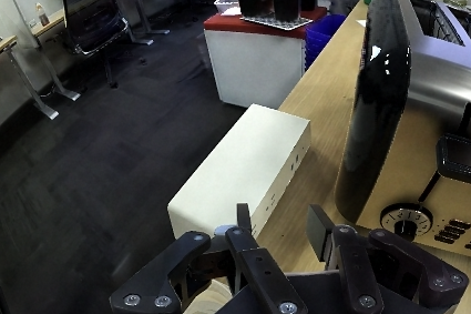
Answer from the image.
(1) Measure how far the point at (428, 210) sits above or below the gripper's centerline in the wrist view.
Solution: Approximately 0.7 centimetres down.
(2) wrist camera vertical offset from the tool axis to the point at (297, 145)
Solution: You need 2.5 centimetres up.
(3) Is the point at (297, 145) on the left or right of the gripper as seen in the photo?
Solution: Right, as far as I can tell.
